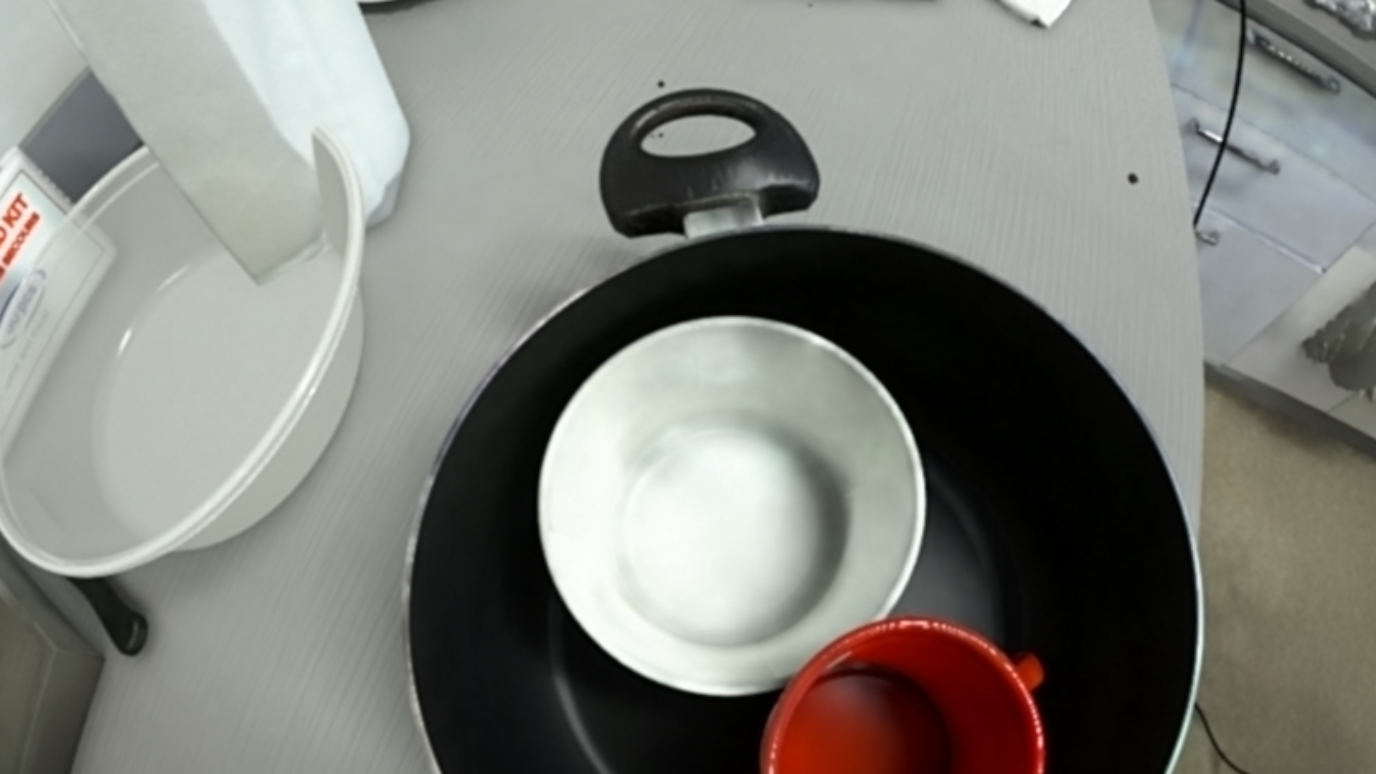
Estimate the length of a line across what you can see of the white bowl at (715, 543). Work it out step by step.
Actual size: about 13.2 cm
Edges: (571, 612), (885, 389)
Apparent size = sqrt((885 - 571)^2 + (612 - 389)^2) = 385 px
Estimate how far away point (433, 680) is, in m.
0.18
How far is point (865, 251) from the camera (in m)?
0.23
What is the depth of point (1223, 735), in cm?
100.1
